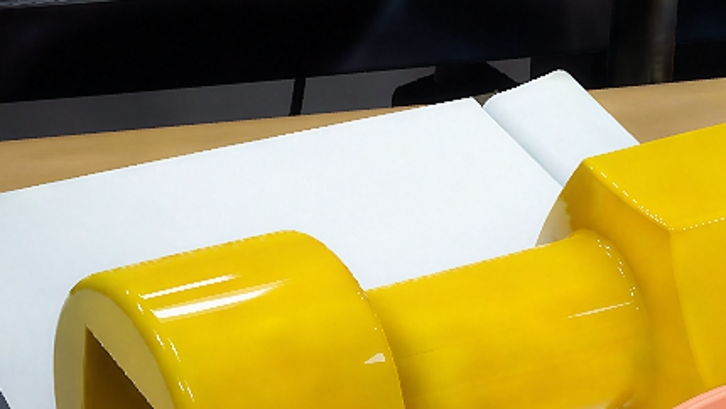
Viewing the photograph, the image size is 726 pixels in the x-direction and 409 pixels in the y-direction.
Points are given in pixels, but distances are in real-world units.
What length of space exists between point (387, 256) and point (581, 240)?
0.140 ft

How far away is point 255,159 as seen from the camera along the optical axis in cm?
37.4

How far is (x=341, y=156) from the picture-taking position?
0.375 metres

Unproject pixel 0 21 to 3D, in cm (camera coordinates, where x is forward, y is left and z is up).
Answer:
(65.1, 6.5, 3.3)

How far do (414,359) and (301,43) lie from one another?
36.6cm

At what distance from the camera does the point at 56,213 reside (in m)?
0.363

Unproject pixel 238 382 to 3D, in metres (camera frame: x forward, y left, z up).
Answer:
(0.290, 0.010, -0.014)

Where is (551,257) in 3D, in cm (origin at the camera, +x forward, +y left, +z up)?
(31.5, -1.6, -0.5)

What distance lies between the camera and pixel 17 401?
334 mm

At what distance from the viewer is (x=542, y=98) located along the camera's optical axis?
384 mm

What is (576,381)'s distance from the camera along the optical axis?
31.2 cm

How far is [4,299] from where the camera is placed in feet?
1.145

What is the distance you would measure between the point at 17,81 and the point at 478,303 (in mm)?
359

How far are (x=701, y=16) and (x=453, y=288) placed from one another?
1.248 ft

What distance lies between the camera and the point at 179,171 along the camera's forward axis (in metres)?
0.371

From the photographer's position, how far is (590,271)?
0.314 m
